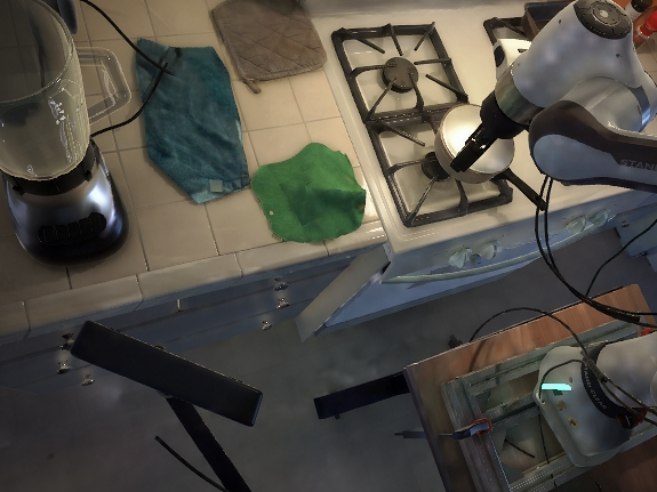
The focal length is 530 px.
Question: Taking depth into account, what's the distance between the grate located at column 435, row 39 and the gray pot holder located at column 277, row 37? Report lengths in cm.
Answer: Around 37.6 cm

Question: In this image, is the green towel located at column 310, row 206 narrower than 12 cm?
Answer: No

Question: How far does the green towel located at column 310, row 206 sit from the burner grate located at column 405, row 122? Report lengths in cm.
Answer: Around 30.5 cm

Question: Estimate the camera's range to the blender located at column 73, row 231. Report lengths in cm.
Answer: Around 75.5 cm

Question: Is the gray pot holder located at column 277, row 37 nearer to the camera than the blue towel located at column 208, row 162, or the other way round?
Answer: The blue towel

